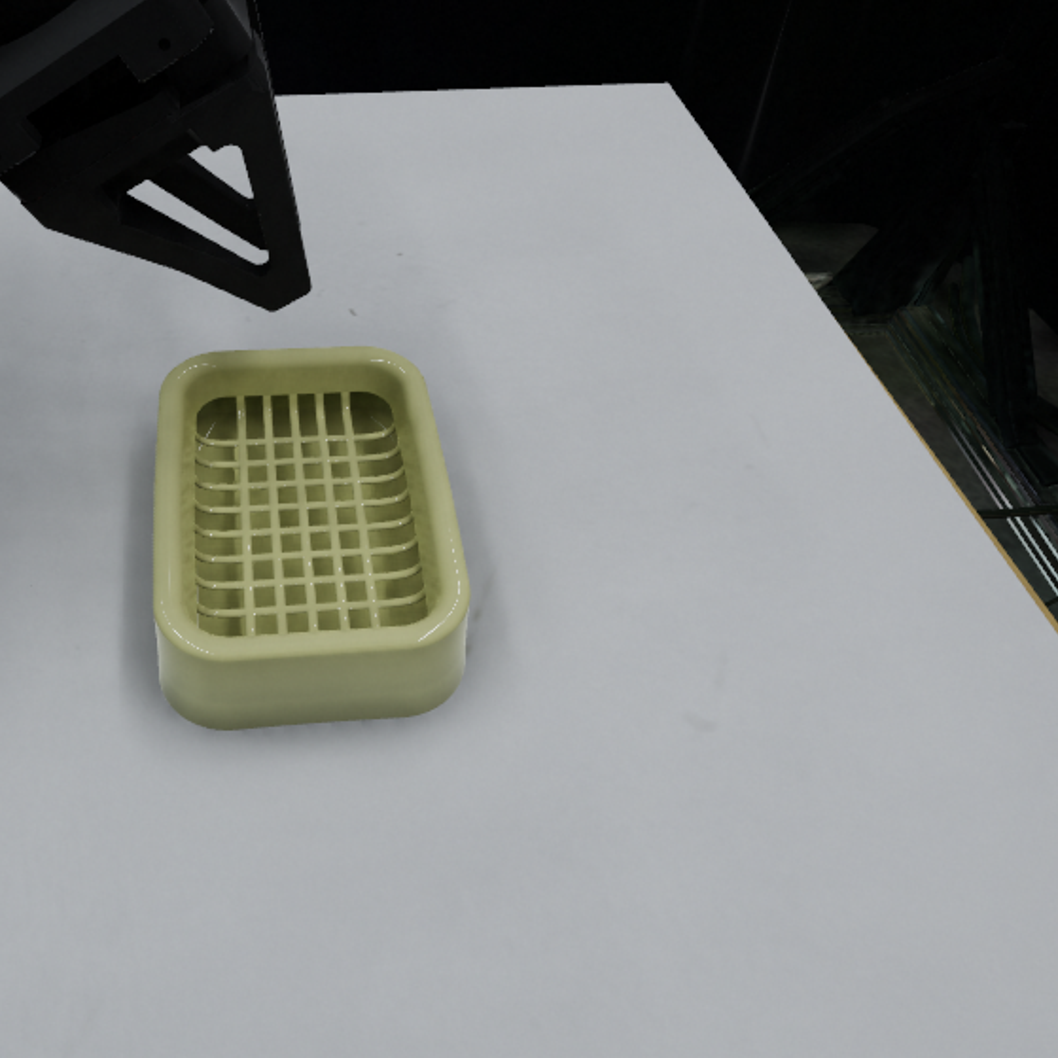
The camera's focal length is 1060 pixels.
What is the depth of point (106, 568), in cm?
32.7
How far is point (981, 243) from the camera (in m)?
1.30
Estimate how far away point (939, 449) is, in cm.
134.2
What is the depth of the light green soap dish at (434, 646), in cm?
29.4
